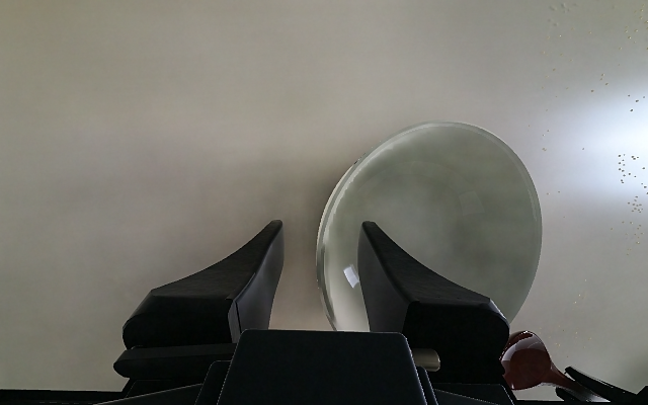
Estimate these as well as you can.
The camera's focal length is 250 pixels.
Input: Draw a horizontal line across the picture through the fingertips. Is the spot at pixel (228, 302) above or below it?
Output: below
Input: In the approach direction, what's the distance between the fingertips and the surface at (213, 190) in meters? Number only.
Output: 0.022
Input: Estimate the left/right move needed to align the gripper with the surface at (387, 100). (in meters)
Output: 0.041 to the right
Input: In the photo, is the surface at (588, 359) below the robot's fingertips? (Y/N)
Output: Y
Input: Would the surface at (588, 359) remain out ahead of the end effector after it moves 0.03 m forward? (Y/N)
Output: Y
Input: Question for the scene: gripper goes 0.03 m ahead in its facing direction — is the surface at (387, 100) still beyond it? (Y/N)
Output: Y
